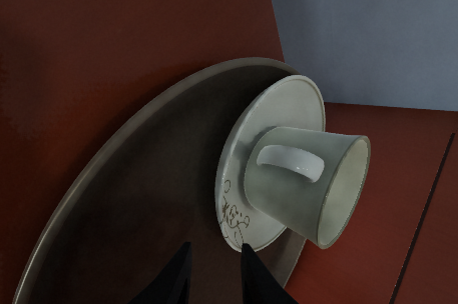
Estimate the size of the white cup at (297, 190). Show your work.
Actual size ~ 6.3 cm
Endpoints: (281, 223), (327, 132)
Size in the image = sqrt((327 - 281)**2 + (223 - 132)**2) = 102 px
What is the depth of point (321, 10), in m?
0.308
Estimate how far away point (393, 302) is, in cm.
21.4
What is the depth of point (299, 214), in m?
0.117
